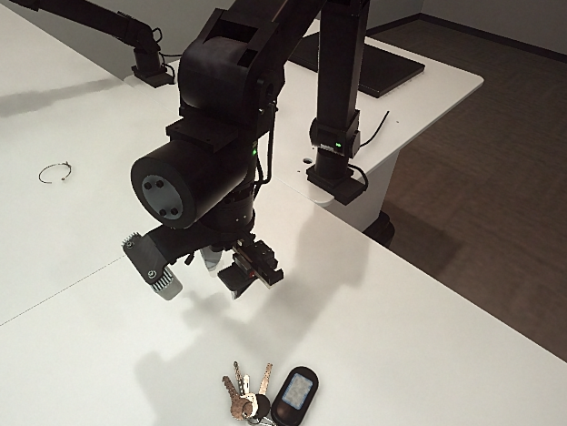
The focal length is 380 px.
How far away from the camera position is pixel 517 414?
0.442 metres

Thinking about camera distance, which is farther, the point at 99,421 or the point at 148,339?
the point at 148,339

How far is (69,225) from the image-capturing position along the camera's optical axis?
1.959ft

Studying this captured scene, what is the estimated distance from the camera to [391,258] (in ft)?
1.981

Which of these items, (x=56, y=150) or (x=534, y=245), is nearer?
(x=56, y=150)

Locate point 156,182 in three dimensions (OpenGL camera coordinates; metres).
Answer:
(-0.092, 0.022, -0.277)

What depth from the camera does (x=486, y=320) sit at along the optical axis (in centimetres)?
53.3

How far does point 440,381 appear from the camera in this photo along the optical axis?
0.462 m

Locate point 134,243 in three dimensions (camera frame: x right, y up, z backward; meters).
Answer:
(-0.143, -0.029, -0.368)

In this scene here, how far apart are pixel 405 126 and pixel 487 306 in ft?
3.109

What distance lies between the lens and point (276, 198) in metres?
0.688

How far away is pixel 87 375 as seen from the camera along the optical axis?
43.1cm

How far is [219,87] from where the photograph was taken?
0.282m

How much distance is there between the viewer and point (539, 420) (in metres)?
0.439

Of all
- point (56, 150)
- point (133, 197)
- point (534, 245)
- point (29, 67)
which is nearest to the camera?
point (133, 197)

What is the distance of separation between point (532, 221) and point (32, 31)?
2.214 meters

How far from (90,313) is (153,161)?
31.3 centimetres

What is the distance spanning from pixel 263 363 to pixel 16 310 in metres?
0.319

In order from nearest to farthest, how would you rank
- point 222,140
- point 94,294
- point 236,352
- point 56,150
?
point 222,140 < point 236,352 < point 94,294 < point 56,150

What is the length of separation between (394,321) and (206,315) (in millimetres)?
253

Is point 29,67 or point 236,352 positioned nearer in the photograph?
point 236,352

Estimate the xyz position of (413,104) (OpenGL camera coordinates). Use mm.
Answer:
(340, 284, -998)

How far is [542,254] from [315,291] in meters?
1.629
